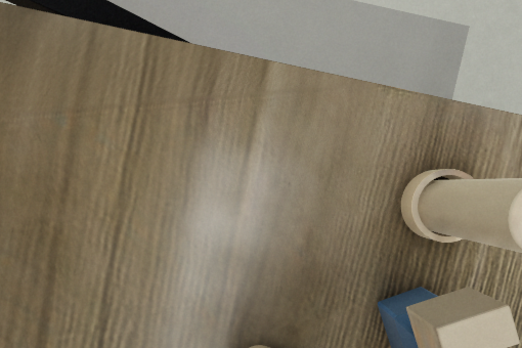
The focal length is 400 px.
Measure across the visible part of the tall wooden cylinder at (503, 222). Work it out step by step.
Actual size ~ 2.9 cm
Endpoints: (502, 178), (504, 248)
Size in the image = sqrt((504 - 502)**2 + (248 - 178)**2) = 70 px
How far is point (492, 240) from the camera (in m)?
0.16
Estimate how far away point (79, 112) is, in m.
0.23
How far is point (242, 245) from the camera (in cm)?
23.7
